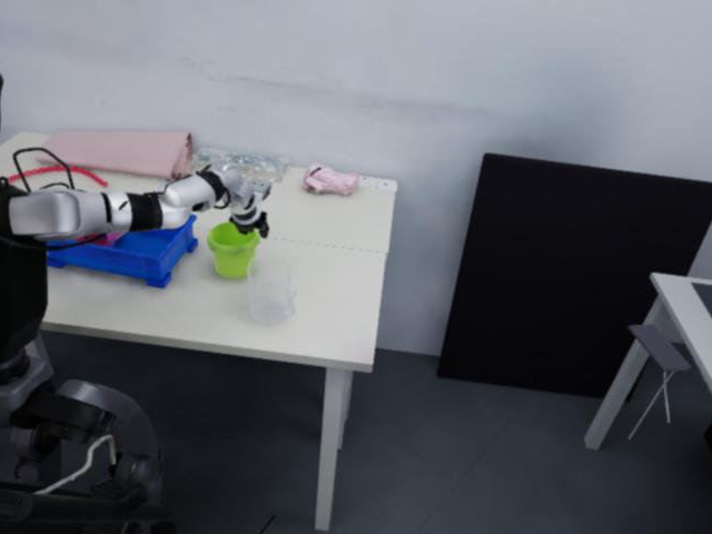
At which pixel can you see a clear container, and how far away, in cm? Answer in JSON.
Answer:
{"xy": [267, 304], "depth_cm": 119.1}

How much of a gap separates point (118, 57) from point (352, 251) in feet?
3.023

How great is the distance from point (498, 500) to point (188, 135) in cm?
150.2

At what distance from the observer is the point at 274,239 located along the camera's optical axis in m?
1.486

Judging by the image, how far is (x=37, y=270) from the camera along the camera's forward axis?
945 mm

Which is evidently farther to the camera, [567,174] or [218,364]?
[218,364]

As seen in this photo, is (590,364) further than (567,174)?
Yes

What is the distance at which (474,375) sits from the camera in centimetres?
213.3

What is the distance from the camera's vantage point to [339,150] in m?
1.783

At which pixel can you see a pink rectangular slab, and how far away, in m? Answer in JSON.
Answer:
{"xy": [176, 150], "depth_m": 1.712}

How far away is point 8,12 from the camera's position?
1.650 metres

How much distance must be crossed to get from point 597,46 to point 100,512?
1.564m

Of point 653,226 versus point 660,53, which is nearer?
point 660,53

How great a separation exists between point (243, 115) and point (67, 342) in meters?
1.130

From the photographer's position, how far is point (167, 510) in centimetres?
120.4

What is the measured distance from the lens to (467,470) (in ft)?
6.065

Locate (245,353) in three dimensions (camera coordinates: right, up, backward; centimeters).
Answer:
(-22.7, -17.8, -117.7)

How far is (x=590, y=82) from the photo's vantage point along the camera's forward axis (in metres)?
1.572

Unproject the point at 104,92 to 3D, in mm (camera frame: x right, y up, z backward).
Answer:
(-767, 531, -1760)
